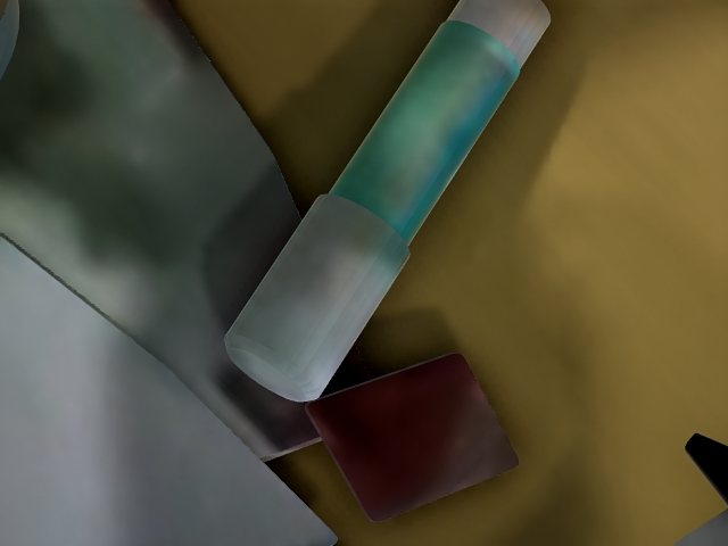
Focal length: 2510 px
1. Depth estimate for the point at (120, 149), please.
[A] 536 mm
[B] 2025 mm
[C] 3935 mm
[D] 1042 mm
[A] 536 mm
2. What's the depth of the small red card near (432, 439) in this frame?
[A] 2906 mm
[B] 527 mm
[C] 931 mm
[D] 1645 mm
[B] 527 mm
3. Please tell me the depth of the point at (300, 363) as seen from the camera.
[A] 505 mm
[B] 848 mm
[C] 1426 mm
[A] 505 mm
